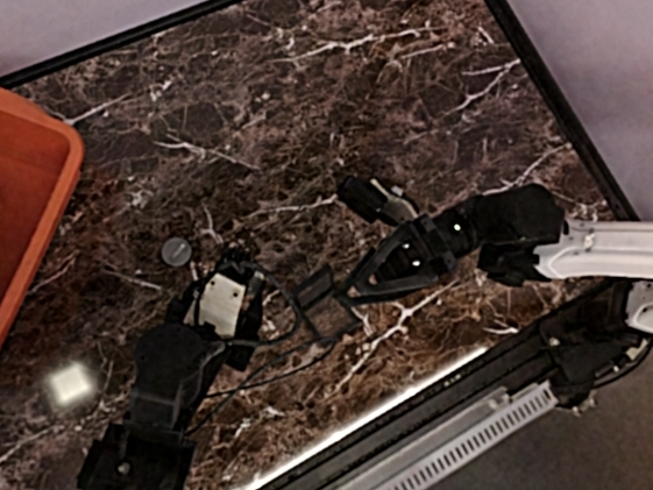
From the viewpoint of this shot, is pixel (71, 343) under 350 millimetres away? (Y/N)
Answer: N.
From the viewpoint of this shot, is pixel (194, 236) under 300 millimetres away? (Y/N)
Answer: N.
From the viewpoint of this shot, is pixel (465, 312) under 1800 millimetres away? (Y/N)
Answer: Y.
From the viewpoint of this shot, is pixel (359, 86) under 2000 millimetres away? (Y/N)
Answer: Y.
From the viewpoint of this shot, is pixel (260, 33) under 1400 millimetres away? (Y/N)
Answer: Y.
From the viewpoint of this shot, is pixel (601, 474) under 400 millimetres away? (Y/N)
Answer: N.
Straight-line distance, pixel (465, 312) to pixel (421, 129)? [mm]
Answer: 316
At what distance from the camera does pixel (421, 129) appear? [mm]
Answer: 879
